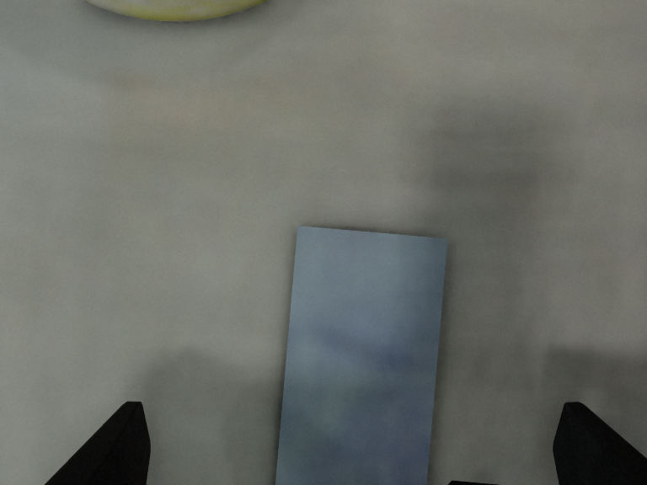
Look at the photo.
Is the spot at pixel x=488, y=121 still farther away than 80 mm along the line the tool tip is pointing?
No.
How far must you still advance to be level with the spot at pixel x=625, y=83?
62 mm.
The spot at pixel x=355, y=265: nearer than 20 mm to the end effector's fingertips?
No.
From the wrist camera, does the spot at pixel x=625, y=83 show up left or right of the gripper?
Right.
